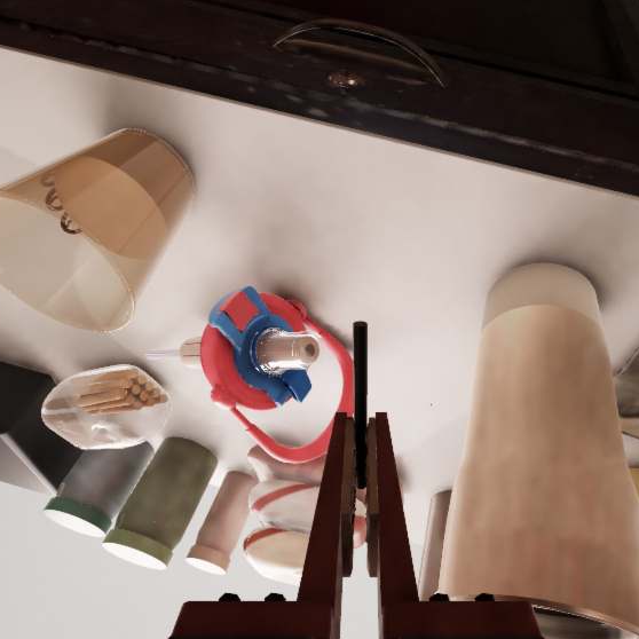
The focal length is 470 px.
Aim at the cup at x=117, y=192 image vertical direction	up
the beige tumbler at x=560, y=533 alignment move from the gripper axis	right: 7.3 cm, down: 4.6 cm
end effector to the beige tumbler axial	0.7 cm
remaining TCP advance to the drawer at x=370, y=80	23.3 cm
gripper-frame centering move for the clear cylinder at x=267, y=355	left: 6.7 cm, down: 5.8 cm
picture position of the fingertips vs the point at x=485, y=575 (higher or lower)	higher
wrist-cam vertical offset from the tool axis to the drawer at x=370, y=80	up: 11.1 cm
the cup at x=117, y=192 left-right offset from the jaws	left: 13.0 cm
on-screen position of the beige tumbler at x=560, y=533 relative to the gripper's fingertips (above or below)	below
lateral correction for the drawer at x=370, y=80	right: 0.4 cm
